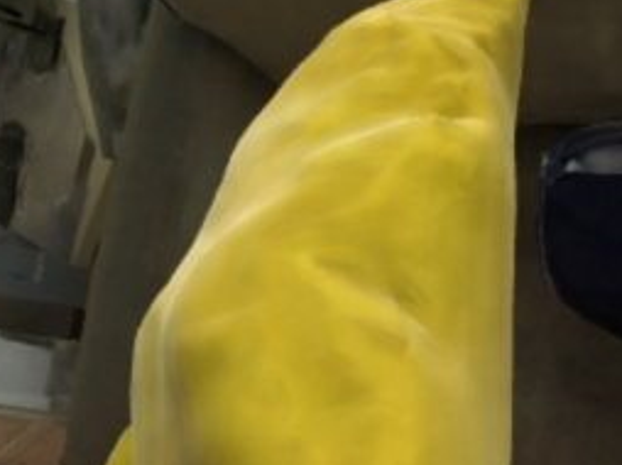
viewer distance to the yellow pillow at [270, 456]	5.7 in
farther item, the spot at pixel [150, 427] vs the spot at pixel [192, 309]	the spot at pixel [150, 427]
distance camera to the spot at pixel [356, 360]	6.3 in
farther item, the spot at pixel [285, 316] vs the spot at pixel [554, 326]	the spot at pixel [554, 326]
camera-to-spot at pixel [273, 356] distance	6.3 in
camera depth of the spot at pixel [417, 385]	6.3 in
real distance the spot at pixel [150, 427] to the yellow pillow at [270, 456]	4.1 in
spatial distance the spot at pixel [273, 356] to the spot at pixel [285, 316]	0.5 in
